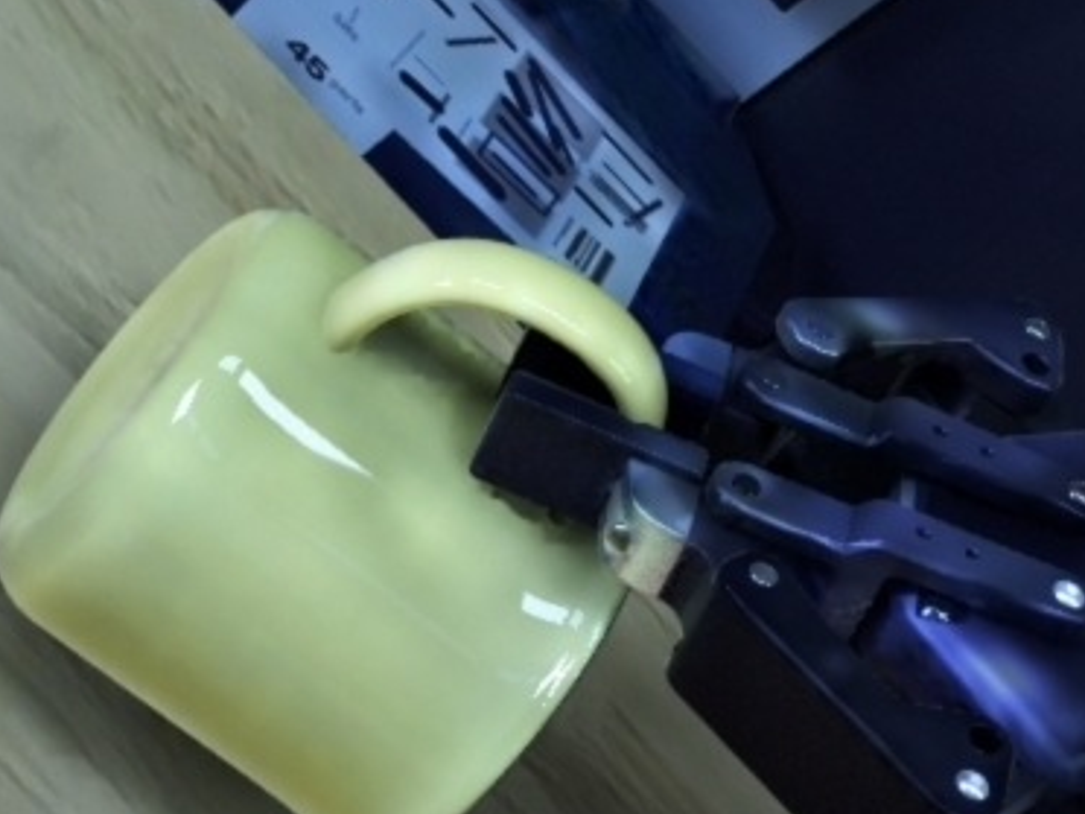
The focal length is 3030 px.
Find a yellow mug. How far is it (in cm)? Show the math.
Position in the image: (249, 468)
Edge pixels: (170, 720), (557, 262)
Apparent span = sqrt((557 - 170)**2 + (720 - 262)**2) = 600 px
Actual span ~ 10.7 cm
Distance from the camera = focal length * actual span / apparent span = 3030 * 10.7 / 600 = 54.0 cm
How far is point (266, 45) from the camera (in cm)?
106.8
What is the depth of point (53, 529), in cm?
51.1
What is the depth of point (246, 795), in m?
0.579
